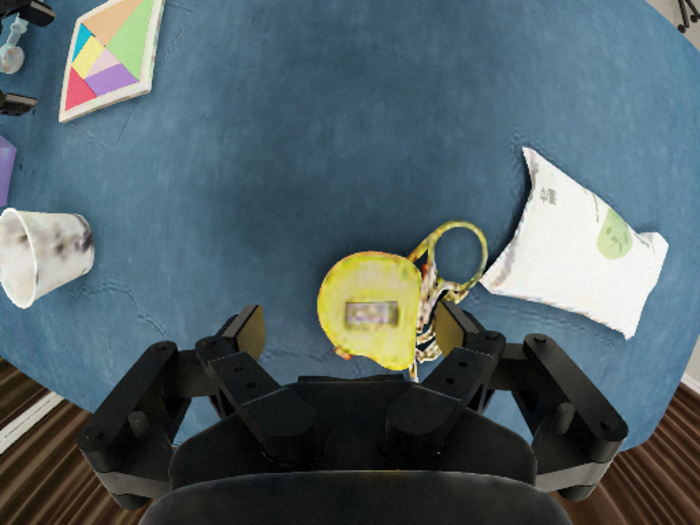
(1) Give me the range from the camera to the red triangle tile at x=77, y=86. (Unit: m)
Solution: 0.175 m from the camera.
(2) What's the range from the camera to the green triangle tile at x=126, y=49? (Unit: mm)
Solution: I'd say 170 mm.
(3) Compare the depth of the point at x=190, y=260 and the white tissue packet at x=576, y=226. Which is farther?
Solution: The point at x=190, y=260 is the farther one.
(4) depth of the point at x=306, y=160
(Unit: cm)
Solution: 20.2 cm.
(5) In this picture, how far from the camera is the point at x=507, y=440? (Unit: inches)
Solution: Close to 2.2 in.
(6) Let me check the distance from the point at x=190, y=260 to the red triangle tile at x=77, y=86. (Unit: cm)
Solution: That's roughly 21.1 cm.
